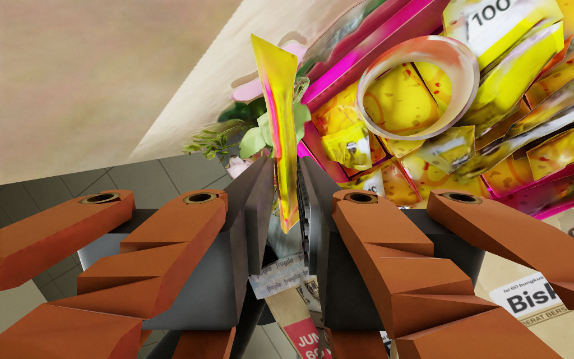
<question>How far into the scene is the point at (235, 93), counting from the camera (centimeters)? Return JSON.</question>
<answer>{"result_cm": 16.7}</answer>
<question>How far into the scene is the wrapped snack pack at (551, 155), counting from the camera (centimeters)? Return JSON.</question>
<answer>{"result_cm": 17.8}</answer>
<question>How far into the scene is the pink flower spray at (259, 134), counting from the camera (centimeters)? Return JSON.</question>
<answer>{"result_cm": 18.8}</answer>
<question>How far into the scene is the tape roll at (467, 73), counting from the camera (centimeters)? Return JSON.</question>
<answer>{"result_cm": 15.9}</answer>
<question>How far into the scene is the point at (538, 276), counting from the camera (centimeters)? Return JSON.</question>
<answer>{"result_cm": 27.2}</answer>
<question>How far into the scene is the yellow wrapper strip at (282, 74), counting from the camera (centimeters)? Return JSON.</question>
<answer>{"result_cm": 9.1}</answer>
